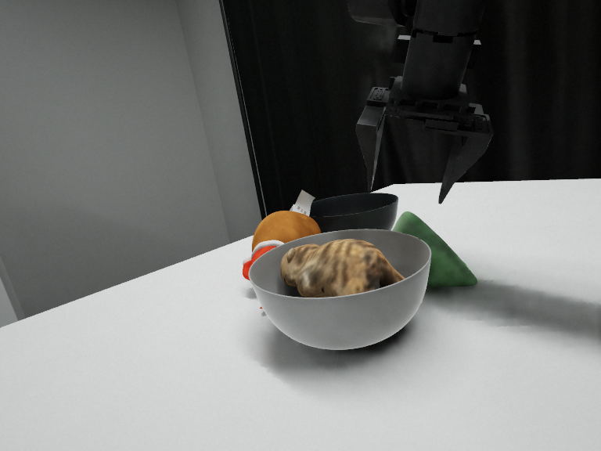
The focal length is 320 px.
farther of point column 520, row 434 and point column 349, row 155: point column 349, row 155
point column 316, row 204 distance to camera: 614 mm
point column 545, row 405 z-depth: 197 mm
